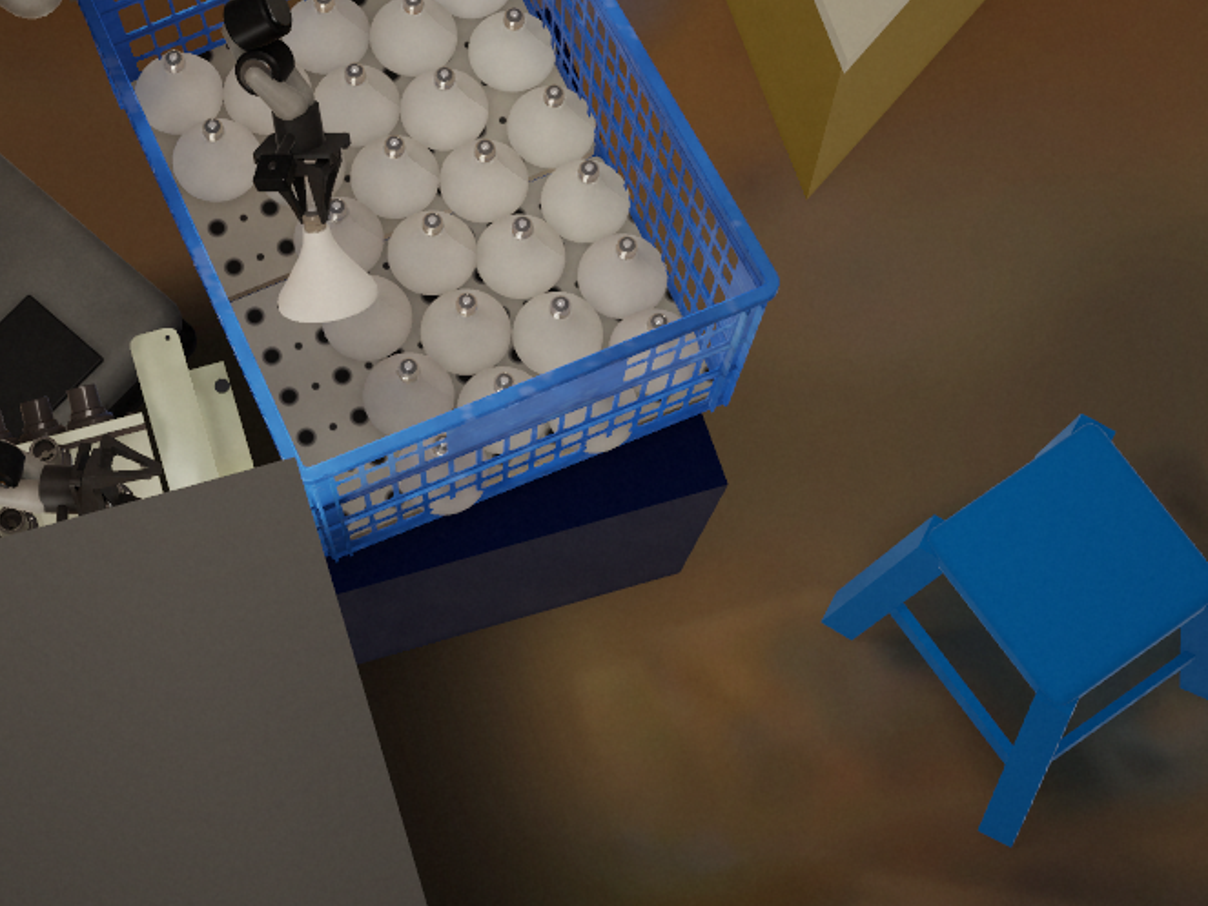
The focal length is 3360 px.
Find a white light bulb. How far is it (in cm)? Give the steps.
Pixel: (485, 175)
Edge pixels: (439, 180), (528, 180)
Span in the image = 528 - 439 = 89 px
True span: about 12.1 cm
Distance from the camera = focal length * true span / span in the image = 3360 * 12.1 / 89 = 456.8 cm
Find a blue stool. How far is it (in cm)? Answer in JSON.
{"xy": [1050, 604], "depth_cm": 441.4}
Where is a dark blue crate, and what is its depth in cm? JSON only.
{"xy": [416, 576], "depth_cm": 441.6}
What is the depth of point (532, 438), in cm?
428.1
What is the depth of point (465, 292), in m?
4.478
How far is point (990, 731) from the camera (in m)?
4.610
